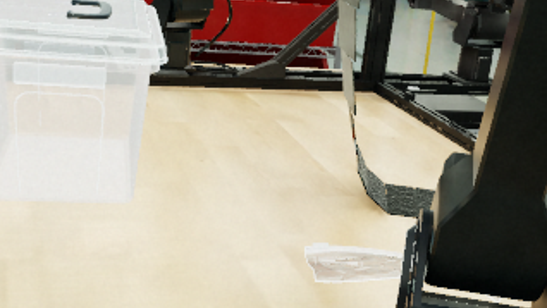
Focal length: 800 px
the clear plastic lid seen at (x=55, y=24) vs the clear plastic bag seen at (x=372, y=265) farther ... The clear plastic lid
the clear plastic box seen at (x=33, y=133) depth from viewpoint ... 0.762 m
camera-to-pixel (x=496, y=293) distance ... 0.466 m
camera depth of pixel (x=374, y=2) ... 1.357 m
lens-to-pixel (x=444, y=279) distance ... 0.465 m
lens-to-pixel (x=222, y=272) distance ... 0.690 m
